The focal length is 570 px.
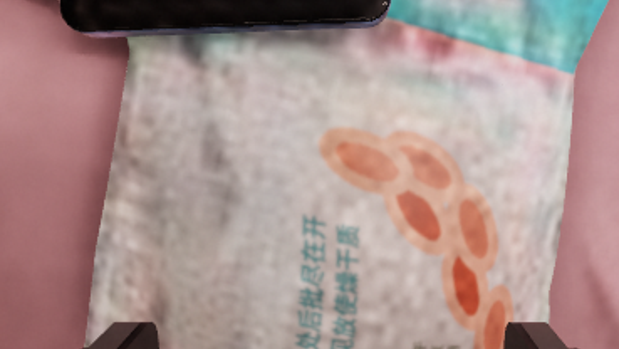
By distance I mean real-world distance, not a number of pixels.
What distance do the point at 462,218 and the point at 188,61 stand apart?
7.7 centimetres

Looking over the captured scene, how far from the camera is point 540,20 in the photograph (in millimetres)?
141

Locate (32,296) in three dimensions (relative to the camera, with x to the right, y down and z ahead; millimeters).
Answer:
(-82, 37, 176)

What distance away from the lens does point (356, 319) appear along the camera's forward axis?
0.136 meters

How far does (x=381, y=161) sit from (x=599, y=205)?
7.2cm

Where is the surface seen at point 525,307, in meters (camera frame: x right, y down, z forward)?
(0.058, 0.036, 0.148)

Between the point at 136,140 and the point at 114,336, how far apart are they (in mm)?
57

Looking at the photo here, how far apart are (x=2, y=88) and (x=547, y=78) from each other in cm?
14.7

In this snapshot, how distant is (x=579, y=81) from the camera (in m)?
0.154

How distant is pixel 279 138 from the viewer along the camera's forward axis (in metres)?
0.137

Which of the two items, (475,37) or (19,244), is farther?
(19,244)

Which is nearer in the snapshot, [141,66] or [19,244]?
[141,66]

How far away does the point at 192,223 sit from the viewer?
5.59 inches

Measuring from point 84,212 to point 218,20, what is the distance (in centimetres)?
7.4

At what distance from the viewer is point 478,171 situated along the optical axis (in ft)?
0.459

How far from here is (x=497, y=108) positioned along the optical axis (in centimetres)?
14.1

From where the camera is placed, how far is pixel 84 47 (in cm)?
16.3

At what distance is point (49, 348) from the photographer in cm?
17.9

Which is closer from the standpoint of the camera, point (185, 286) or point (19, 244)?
point (185, 286)

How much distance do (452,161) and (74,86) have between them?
0.345 feet

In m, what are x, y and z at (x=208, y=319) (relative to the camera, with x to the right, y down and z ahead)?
(-0.025, 0.036, 0.143)
